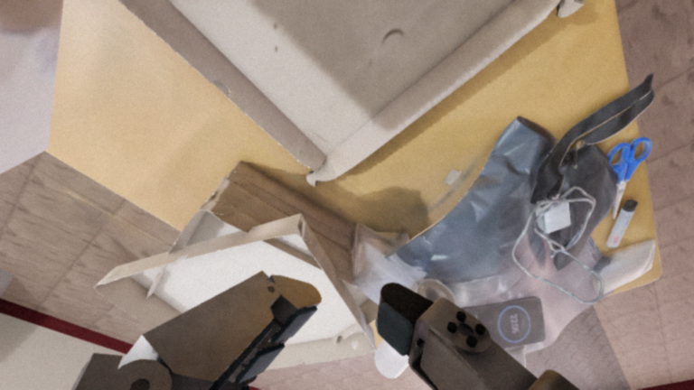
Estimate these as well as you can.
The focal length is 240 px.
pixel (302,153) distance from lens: 36.9 cm.
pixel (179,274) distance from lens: 40.4 cm.
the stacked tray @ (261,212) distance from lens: 37.0 cm.
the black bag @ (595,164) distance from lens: 38.5 cm.
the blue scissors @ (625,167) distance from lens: 41.2 cm.
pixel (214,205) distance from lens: 32.1 cm.
